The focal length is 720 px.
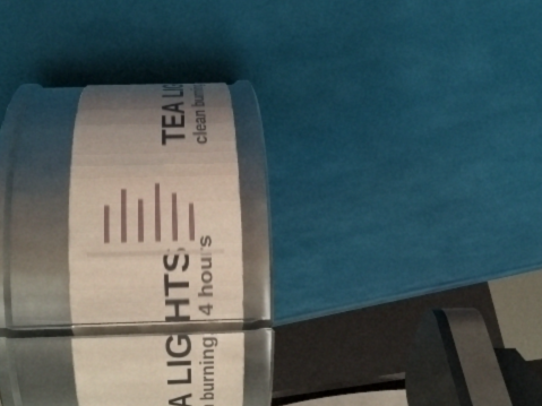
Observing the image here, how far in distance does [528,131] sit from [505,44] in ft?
0.10

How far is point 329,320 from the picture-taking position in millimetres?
326

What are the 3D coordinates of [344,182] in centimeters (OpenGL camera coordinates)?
(1.6, 0.5, -16.5)

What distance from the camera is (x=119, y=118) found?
102mm

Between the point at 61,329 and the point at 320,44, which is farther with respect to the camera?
the point at 320,44

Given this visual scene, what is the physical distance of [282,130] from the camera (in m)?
0.14

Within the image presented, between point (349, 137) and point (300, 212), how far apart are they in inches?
1.23

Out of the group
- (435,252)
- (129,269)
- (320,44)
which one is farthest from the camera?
(435,252)

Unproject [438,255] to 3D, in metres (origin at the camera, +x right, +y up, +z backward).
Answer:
(0.046, -0.014, -0.203)

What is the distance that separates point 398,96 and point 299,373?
20.3 cm

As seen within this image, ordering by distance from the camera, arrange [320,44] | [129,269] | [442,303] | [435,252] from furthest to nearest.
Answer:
[442,303] → [435,252] → [320,44] → [129,269]

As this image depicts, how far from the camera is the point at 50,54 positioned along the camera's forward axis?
120 mm

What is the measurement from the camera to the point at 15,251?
92 mm

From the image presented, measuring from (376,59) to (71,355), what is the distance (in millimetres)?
73

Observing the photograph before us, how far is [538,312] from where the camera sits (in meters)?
1.65

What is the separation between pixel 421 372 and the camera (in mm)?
111

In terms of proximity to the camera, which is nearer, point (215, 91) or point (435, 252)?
point (215, 91)

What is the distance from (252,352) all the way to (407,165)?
0.08m

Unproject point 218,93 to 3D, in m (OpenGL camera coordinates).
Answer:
(-0.008, 0.017, -0.110)

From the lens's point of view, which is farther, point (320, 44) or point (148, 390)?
point (320, 44)

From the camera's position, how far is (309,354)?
0.32 m

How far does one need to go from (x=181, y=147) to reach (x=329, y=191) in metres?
0.07

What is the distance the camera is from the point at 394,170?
0.16 metres
